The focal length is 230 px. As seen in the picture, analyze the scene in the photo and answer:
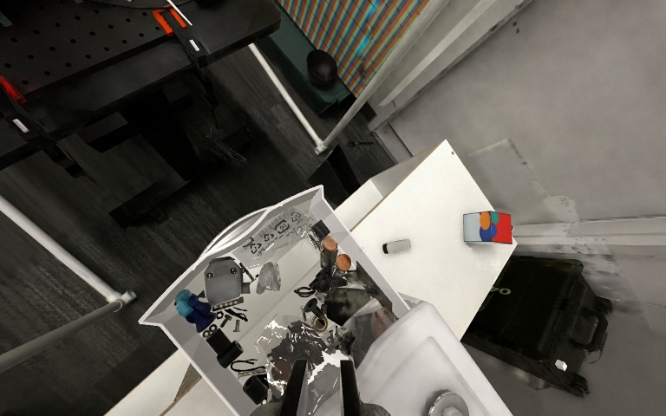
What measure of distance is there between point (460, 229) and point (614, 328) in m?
1.091

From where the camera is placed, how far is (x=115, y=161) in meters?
0.956

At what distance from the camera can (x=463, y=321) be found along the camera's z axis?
1.428ft

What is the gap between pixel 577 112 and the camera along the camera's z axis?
80.3 cm

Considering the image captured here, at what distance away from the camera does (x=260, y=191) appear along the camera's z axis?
3.781 ft

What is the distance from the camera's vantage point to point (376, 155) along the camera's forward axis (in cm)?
144.0

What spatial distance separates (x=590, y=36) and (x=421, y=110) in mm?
620

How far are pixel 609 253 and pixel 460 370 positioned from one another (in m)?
1.190

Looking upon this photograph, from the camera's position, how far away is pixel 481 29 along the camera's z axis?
0.734 m

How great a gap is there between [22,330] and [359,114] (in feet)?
5.540

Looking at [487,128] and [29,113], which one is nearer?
[29,113]

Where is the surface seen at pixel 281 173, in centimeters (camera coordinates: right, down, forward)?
(-27.1, -18.0, 120.4)

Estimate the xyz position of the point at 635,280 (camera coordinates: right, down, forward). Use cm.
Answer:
(119.0, 28.5, 90.1)

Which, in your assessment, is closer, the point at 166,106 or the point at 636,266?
the point at 166,106

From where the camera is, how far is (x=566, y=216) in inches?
41.24

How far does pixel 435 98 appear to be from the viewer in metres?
1.125

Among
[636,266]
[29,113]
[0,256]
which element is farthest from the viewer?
[636,266]
